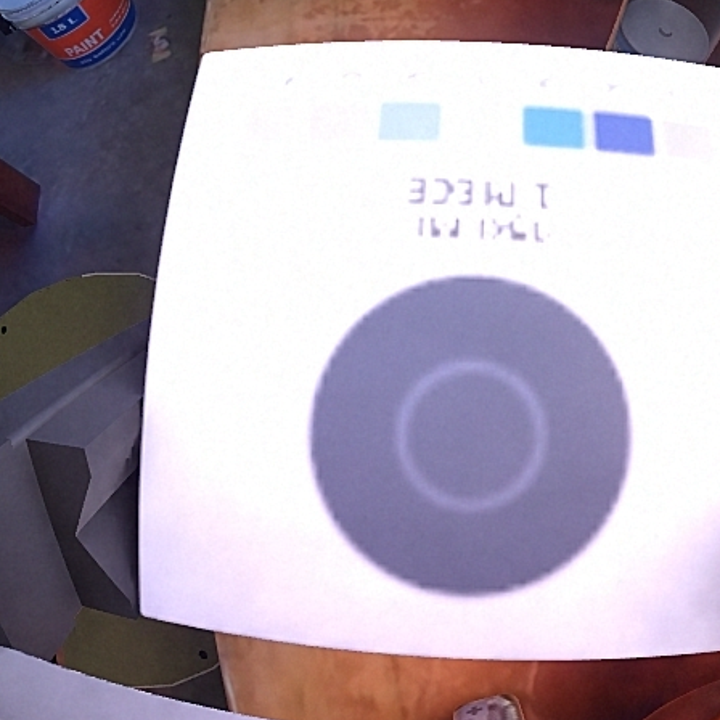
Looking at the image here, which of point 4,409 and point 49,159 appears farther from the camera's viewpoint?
point 49,159

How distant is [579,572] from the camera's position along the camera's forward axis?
0.164ft

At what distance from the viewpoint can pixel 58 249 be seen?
3.901ft

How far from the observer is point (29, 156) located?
124.8 cm

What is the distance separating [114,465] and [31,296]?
85.4cm

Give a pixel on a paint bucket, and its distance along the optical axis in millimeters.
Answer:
(81, 32), 1129 millimeters

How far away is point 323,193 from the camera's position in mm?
59

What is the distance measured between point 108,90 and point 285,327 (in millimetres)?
1473

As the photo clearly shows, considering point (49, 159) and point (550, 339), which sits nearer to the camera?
point (550, 339)

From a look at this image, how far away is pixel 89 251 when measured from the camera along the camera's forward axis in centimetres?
117.4

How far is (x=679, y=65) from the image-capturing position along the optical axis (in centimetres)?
5.4

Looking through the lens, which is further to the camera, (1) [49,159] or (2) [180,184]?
(1) [49,159]

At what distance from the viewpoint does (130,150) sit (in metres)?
1.20

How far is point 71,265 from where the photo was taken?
3.860 feet

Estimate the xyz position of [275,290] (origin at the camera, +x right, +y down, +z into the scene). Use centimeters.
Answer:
(-0.8, -0.7, 5.8)

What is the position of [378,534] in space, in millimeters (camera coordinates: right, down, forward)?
(2, 16, 54)

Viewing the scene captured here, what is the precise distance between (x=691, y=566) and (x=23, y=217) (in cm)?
141.3
